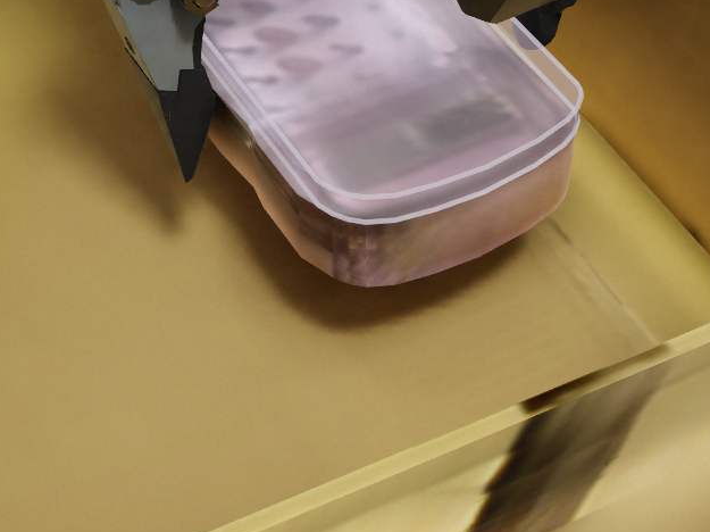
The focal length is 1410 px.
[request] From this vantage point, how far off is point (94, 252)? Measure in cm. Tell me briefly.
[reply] About 36.5cm.
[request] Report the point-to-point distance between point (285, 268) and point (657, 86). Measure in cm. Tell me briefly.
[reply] The distance is about 10.5cm.
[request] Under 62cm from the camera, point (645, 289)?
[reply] Yes
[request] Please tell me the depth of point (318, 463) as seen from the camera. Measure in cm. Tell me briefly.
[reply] Maybe 32.3cm.
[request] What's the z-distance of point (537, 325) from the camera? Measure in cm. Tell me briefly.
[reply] The depth is 34.8cm.
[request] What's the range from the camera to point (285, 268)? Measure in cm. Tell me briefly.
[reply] It's about 36.1cm away.
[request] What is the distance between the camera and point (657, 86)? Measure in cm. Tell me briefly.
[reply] Approximately 35.5cm.
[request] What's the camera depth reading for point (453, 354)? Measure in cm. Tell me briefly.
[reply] About 34.3cm from the camera.
